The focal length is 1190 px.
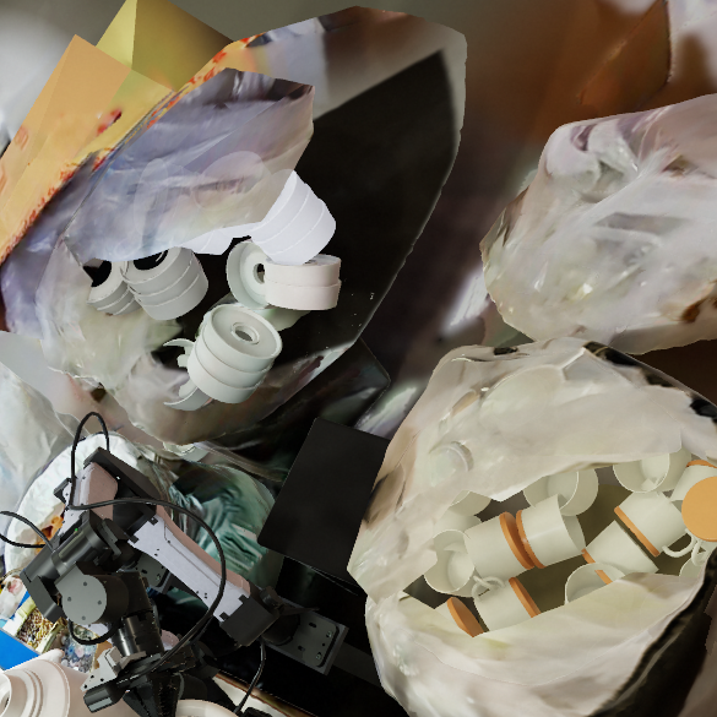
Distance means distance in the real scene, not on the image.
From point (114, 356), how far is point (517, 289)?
0.961 meters

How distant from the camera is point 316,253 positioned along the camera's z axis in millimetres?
2472

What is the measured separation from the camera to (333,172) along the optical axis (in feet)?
9.044

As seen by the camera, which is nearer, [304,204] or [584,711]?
[584,711]

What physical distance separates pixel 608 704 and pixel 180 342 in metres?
1.364

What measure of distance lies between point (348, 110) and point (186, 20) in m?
0.422

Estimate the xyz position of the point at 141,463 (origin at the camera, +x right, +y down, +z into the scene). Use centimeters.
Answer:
(-44.8, 21.8, 244.2)

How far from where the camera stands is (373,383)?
280.2 cm

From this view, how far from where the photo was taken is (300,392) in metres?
2.681

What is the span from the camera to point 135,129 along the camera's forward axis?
253.7cm

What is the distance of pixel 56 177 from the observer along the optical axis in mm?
2427

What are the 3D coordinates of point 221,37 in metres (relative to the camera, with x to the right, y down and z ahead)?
(-0.325, -0.757, 2.843)

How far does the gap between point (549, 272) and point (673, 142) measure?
0.332 m

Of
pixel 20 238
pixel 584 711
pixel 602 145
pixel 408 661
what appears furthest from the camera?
pixel 20 238

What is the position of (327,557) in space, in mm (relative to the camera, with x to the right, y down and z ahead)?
(-59, 382, 2275)

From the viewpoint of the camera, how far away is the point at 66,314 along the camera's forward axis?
2.524 meters

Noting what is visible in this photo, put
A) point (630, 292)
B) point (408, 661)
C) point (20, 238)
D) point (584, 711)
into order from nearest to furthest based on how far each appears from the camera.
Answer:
point (584, 711) < point (408, 661) < point (630, 292) < point (20, 238)

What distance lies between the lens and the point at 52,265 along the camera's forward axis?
2483 millimetres

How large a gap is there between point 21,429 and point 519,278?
1.180 meters

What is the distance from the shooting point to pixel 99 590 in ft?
4.379

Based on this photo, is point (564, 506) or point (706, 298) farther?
point (706, 298)

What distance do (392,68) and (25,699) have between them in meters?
1.643
